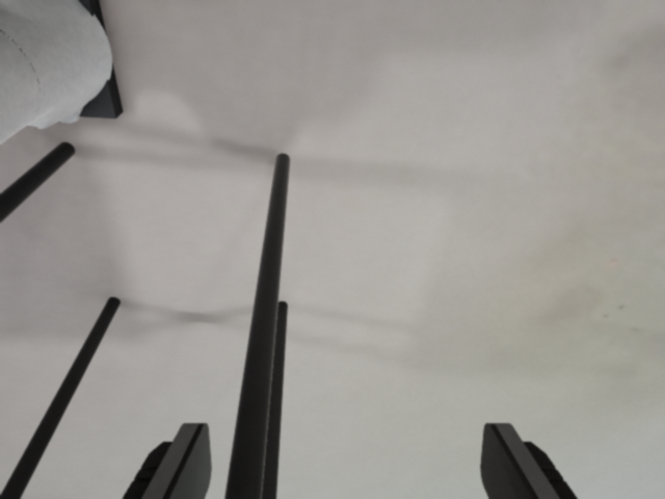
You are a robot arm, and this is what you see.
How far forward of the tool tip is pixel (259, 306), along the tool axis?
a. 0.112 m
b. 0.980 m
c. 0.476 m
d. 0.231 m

d

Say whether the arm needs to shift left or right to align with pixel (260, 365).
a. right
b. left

b

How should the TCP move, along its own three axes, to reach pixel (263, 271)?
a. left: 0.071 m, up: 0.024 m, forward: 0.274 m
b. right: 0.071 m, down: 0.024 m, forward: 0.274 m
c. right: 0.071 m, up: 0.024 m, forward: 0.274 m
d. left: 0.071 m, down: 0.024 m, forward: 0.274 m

d

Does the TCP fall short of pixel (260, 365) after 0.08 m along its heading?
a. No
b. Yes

b

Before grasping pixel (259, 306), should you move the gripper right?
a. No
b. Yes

a

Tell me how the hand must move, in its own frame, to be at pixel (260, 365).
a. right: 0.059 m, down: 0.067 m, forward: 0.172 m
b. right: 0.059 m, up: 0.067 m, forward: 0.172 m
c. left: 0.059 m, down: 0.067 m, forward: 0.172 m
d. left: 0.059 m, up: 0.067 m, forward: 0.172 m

c

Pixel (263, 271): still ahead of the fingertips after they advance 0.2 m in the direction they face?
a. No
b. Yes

b

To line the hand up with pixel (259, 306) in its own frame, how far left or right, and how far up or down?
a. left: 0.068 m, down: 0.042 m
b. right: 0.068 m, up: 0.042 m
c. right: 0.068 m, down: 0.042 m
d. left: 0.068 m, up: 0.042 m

a

